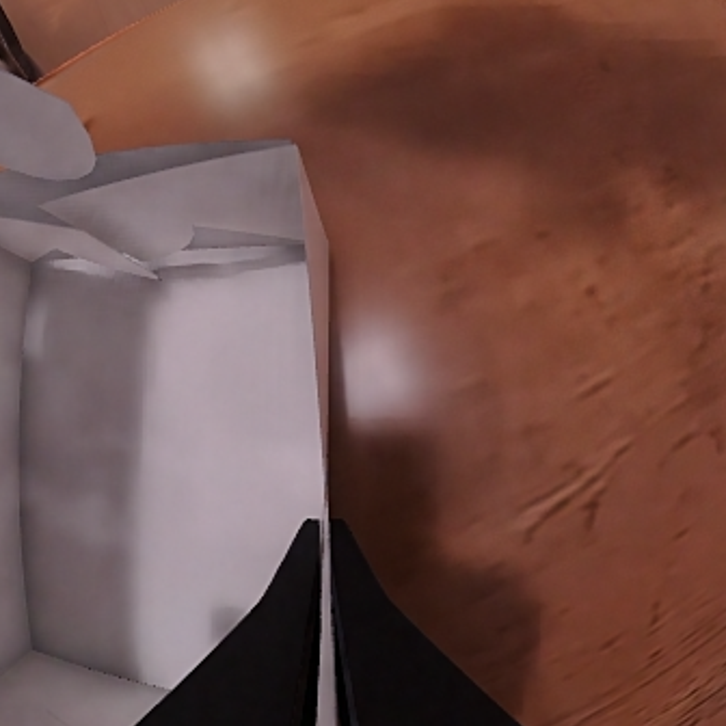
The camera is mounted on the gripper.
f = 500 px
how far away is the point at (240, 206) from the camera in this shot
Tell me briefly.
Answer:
Depth: 12.0 cm.
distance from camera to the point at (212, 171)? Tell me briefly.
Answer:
Approximately 9.9 cm.
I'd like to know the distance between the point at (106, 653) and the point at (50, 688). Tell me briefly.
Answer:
I get 2.7 cm.
